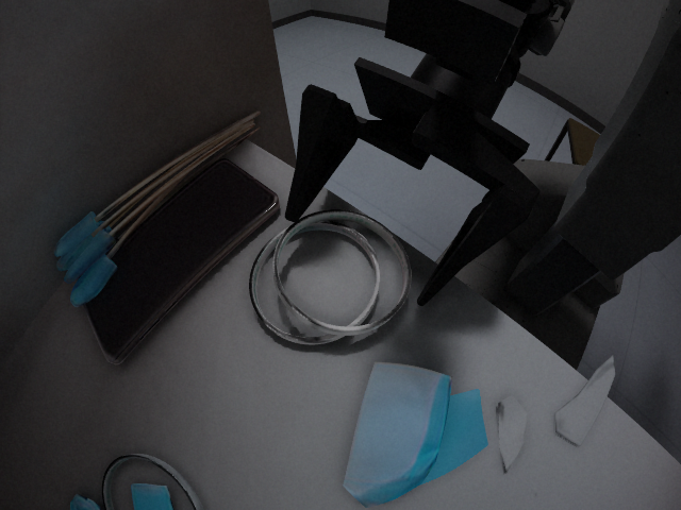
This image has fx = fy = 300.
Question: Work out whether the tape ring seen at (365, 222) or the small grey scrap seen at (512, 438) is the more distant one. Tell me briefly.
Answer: The tape ring, I'd say.

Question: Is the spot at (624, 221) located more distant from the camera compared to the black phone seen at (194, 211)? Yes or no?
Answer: yes

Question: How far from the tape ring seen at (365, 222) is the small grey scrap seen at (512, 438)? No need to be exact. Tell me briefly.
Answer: Best guess: 17 cm.

